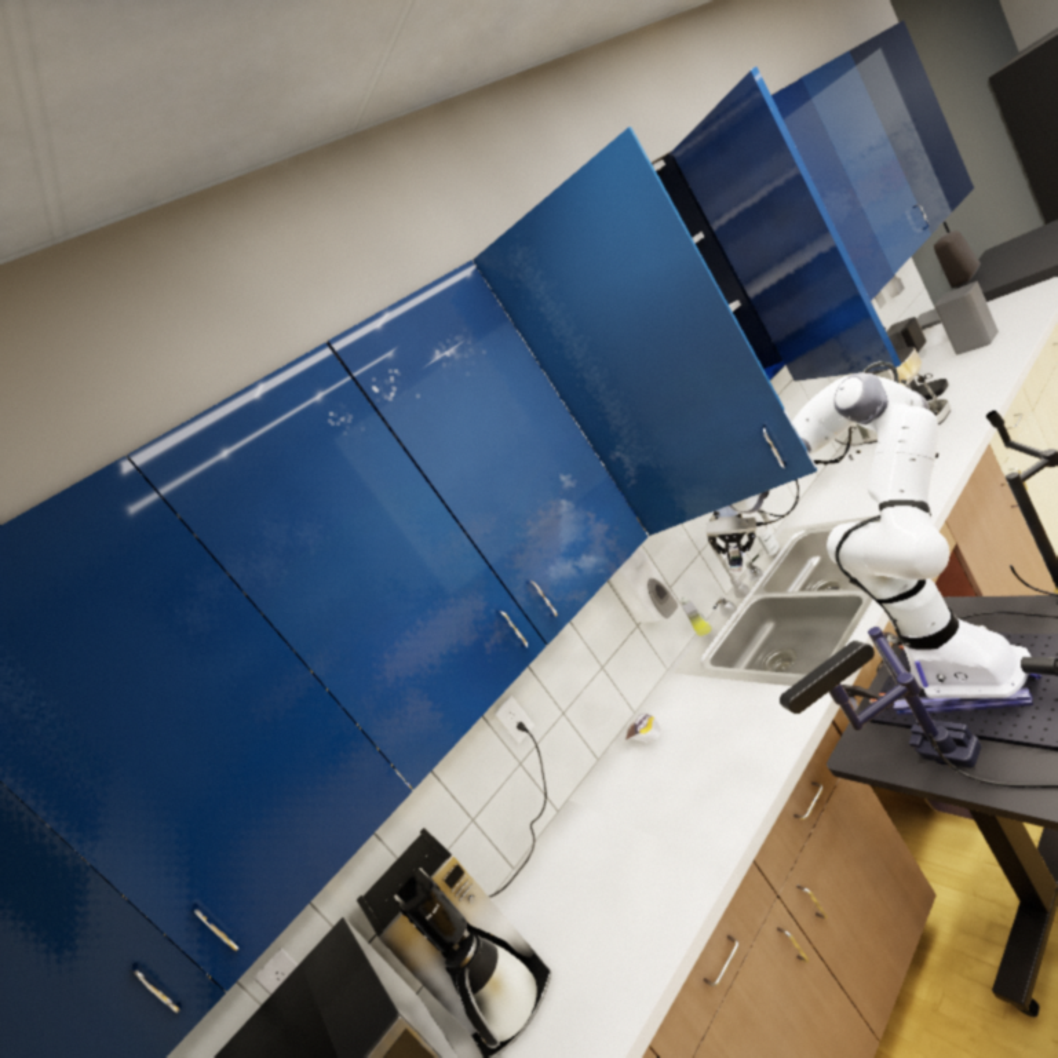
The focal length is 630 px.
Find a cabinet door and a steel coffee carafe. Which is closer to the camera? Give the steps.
Cabinet door: at (774, 197), depth ~ 170.7 cm
Steel coffee carafe: at (493, 1014), depth ~ 133.0 cm
Comparison: 133.0 < 170.7
Closer to the camera: steel coffee carafe
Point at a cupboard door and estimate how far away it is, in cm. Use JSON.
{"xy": [175, 719], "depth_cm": 109.2}
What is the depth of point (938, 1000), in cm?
171.0
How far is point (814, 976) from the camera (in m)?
1.531
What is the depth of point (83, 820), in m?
1.010
